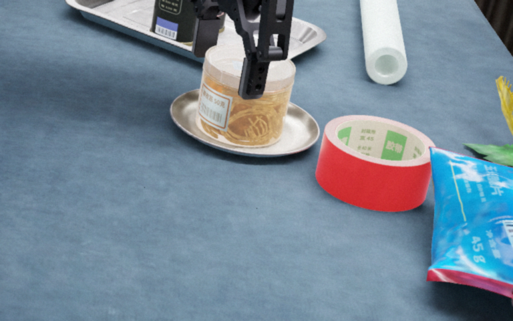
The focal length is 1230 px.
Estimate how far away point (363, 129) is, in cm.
111.2
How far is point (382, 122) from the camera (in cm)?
111.0
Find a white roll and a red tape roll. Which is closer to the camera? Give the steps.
White roll: at (380, 13), depth: about 138.6 cm
Red tape roll: at (384, 155), depth: about 112.3 cm
Comparison: 112.3 < 138.6
Answer: red tape roll
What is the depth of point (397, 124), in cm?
111.2
